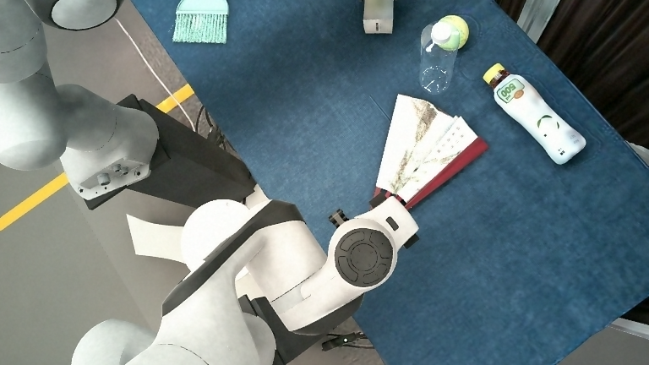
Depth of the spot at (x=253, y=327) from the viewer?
The spot at (x=253, y=327) sits about 99.7 centimetres away.
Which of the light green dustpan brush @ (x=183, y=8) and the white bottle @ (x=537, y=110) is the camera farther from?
The more distant is the light green dustpan brush.
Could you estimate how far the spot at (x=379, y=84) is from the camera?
It's 108.8 centimetres away.
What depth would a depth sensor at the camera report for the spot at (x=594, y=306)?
Depth: 95.8 centimetres.
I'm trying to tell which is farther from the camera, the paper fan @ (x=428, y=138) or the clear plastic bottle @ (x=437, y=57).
That's the paper fan.
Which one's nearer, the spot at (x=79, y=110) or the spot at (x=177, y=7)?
Looks like the spot at (x=79, y=110).
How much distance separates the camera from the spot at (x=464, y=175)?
The spot at (x=464, y=175) sits about 103.2 centimetres away.
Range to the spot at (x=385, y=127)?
Roughly 107.2 centimetres.
